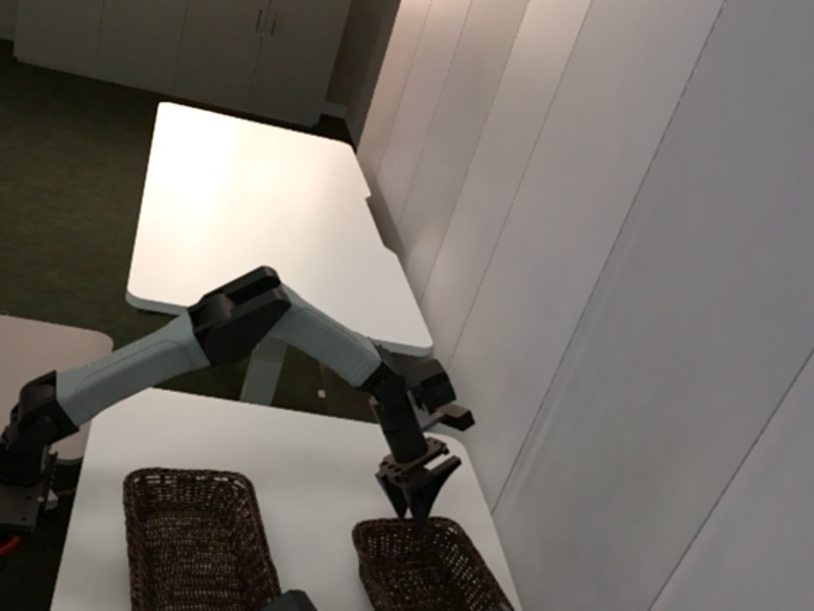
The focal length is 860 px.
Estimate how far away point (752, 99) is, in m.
1.018
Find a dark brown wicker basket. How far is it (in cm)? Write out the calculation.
Location: (134, 501)
Endpoints: (125, 538), (266, 538)
Apparent size = 266 - 125 = 141 px
Physical size ≈ 19.6 cm
Distance from the camera = focal length × physical size / apparent size = 860 × 19.6 / 141 = 119.5 cm
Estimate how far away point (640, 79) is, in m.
1.274
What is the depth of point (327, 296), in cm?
205.0
